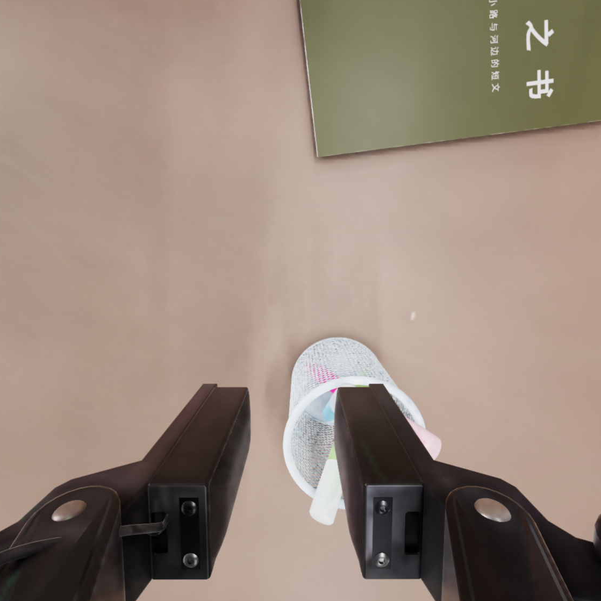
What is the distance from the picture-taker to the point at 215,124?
26.2cm

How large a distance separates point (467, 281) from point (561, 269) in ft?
0.28

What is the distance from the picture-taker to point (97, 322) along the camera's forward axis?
0.957 ft

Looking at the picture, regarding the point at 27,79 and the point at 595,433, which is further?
the point at 595,433

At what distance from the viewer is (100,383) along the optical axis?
30.2 centimetres

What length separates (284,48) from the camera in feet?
0.83

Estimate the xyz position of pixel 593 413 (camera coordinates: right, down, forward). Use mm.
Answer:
(279, 107, 313)

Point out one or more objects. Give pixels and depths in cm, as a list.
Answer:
- mesh pen holder (311, 398): 20.2 cm

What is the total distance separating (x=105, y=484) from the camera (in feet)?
0.20

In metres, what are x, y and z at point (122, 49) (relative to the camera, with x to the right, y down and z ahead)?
(-0.140, -0.198, 0.251)

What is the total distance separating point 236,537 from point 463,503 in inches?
14.18

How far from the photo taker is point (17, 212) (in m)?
0.27

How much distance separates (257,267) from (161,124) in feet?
0.46

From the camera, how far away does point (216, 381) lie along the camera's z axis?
30.3 cm

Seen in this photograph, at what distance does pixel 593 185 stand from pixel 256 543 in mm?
453

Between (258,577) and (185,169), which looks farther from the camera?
(258,577)

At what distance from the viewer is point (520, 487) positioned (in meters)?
0.33
